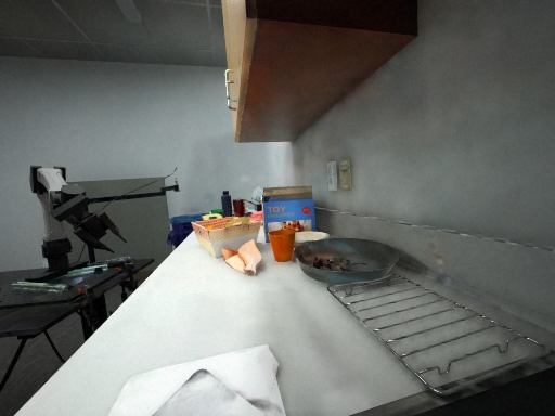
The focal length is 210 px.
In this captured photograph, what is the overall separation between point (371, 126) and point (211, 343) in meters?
0.623

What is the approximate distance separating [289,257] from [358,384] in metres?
0.378

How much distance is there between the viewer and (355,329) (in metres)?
0.294

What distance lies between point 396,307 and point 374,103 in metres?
0.504

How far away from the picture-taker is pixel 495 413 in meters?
0.174

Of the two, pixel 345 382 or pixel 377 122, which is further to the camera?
pixel 377 122

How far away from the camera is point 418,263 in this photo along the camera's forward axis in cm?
45.6

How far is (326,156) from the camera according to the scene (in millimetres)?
865

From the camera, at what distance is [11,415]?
1.101 meters

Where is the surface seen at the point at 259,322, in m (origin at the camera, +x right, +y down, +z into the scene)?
(-0.028, 0.179, 0.327)

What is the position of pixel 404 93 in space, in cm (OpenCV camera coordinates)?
(28.6, -25.7, 47.0)

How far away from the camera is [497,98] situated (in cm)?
31.4

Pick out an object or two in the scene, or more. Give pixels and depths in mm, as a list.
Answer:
- white paper (266, 361): 247 mm
- orange cup (285, 249): 573 mm
- cabinet door (246, 34): 391 mm
- peach cloth (243, 259): 583 mm
- dark grey round pan (365, 256): 569 mm
- metal wire rack (454, 360): 218 mm

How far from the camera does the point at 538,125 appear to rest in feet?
0.905

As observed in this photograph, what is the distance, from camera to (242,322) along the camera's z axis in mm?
330

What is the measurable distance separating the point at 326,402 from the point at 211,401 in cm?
10.9

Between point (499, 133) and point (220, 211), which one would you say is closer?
point (499, 133)
